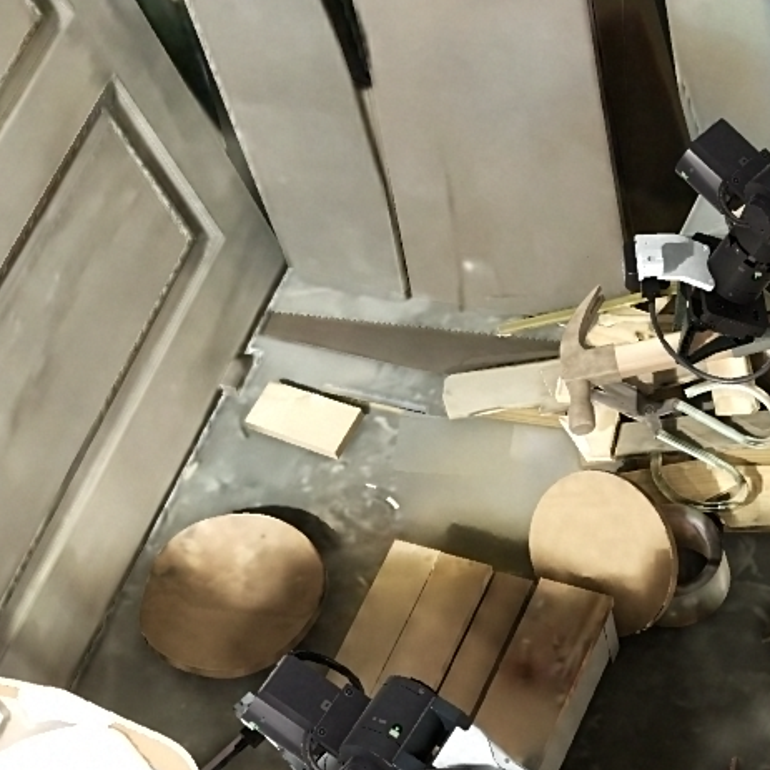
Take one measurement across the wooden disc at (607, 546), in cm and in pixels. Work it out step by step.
Real span ≈ 15.8 cm
Opposite edges: (540, 499), (673, 593)
Span in pixels = √((673 - 540)² + (593 - 499)²) = 163 px
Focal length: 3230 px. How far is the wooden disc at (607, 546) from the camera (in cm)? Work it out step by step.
Depth = focal length · real span / span in pixels = 3230 · 15.8 / 163 = 313.1 cm
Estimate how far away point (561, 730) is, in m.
2.897
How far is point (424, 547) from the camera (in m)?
3.011
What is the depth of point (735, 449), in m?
3.076
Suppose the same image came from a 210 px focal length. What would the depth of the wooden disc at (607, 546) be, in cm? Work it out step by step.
Depth = focal length · real span / span in pixels = 210 · 15.8 / 163 = 20.4 cm
